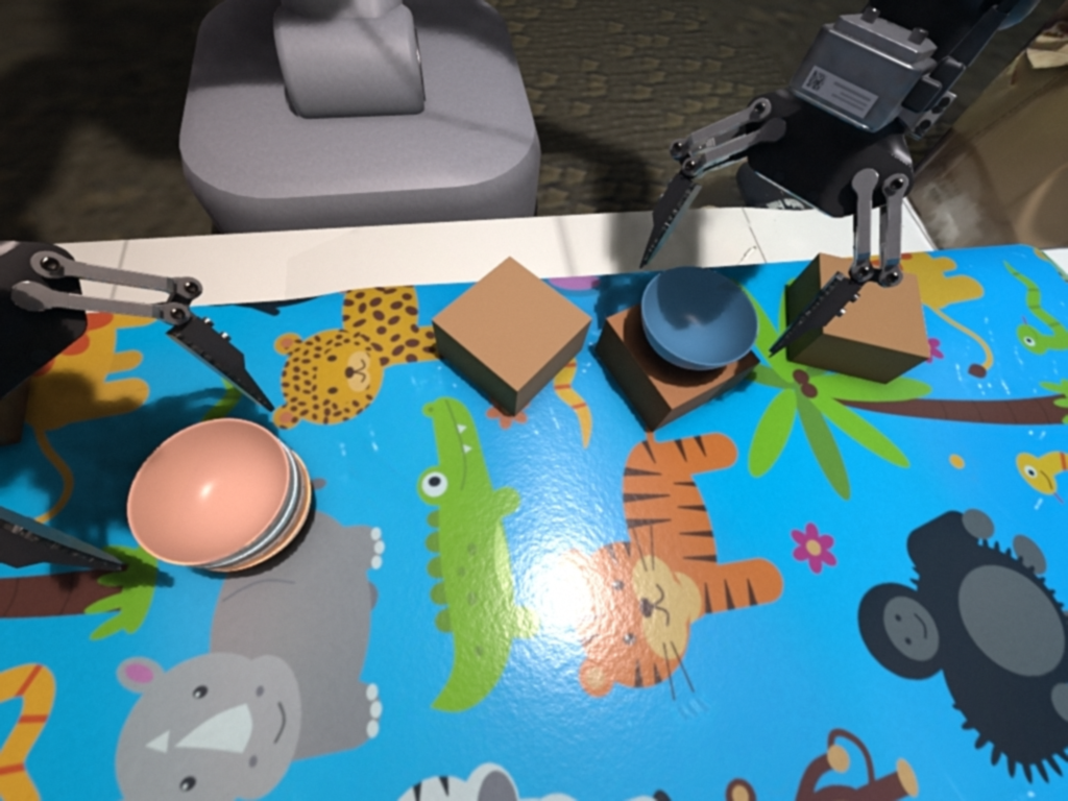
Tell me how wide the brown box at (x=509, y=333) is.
92mm

